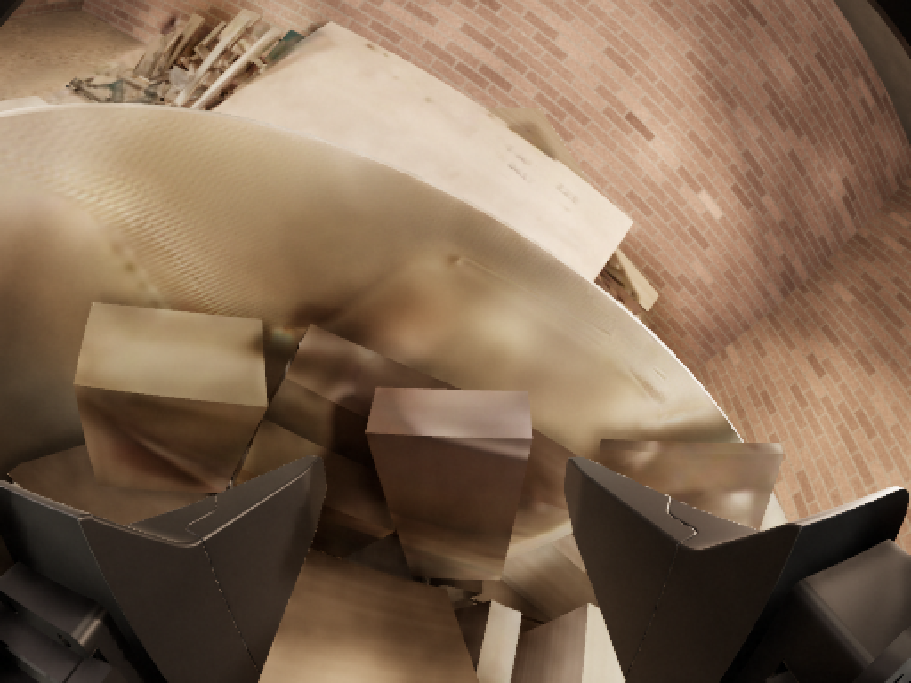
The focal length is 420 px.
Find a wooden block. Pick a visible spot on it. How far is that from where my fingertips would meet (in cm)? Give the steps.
Where the fingertips would meet: pixel (444, 479), depth ≈ 10.5 cm
Wooden block: pixel (456, 470), depth ≈ 11.3 cm
Ahead = object depth - fingertip depth = 11.3 - 10.5 = 0.8 cm
Right of the fingertips ≈ 0.3 cm
Down from the fingertips ≈ 0.0 cm
Total distance = √(ahead² + right² + down²) = √(0.8² + 0.3² + 0.0²) = 0.9 cm
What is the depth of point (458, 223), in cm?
13.1
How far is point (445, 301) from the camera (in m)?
0.151
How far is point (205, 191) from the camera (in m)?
0.099
